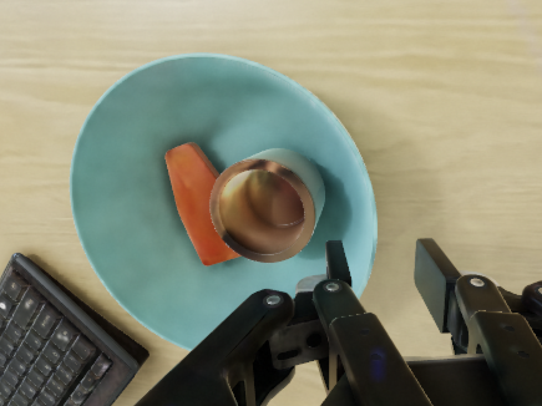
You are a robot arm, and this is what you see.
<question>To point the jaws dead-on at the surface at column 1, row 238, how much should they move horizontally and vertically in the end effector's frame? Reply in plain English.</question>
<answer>Move the gripper 28.4 cm left and 5.4 cm down.</answer>
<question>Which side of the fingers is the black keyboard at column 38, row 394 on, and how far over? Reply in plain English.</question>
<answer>From here, 26.7 cm left.</answer>
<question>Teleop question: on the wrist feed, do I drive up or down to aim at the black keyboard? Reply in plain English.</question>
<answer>Down in the wrist-cam view.</answer>
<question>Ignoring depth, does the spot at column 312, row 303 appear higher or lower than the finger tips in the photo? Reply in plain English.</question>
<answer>The spot at column 312, row 303 is lower in the photo.</answer>
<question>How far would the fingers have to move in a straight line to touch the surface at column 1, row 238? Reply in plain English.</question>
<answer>Around 32.9 cm to the surface at column 1, row 238.</answer>
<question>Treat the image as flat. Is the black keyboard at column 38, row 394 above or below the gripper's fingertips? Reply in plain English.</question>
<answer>In the image, the black keyboard at column 38, row 394 is below the gripper's fingertips.</answer>
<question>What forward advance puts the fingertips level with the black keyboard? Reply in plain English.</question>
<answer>I'd say 13.6 cm.</answer>
